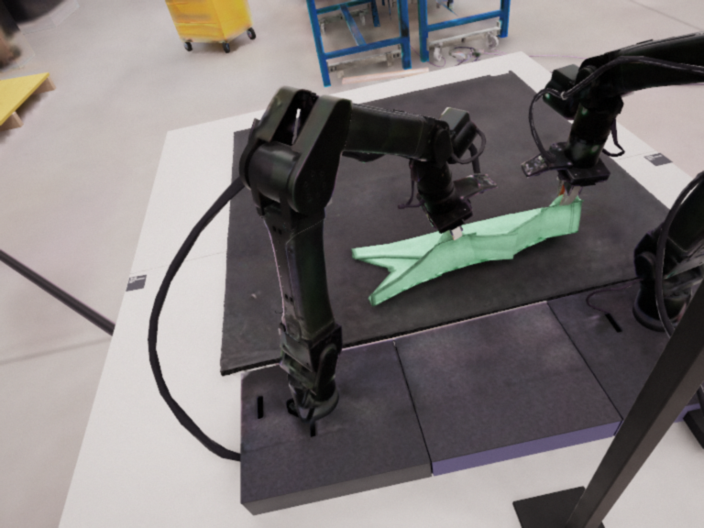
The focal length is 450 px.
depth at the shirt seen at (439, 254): 861 mm.
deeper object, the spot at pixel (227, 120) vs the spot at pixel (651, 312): The spot at pixel (227, 120).
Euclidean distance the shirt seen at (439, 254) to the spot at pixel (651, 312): 352 mm.
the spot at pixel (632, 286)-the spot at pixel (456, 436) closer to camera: The spot at pixel (456, 436).
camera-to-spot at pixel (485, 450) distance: 620 mm.
